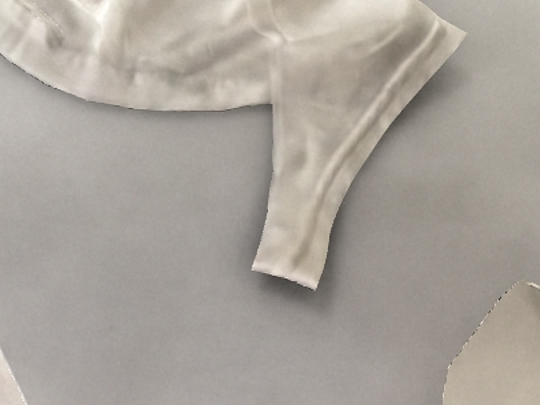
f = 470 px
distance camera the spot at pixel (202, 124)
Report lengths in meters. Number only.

0.213

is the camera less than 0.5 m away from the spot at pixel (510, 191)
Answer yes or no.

yes

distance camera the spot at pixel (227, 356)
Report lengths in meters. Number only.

0.164

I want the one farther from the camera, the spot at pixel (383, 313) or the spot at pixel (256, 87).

spot at pixel (256, 87)

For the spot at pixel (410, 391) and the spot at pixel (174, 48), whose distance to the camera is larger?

spot at pixel (174, 48)

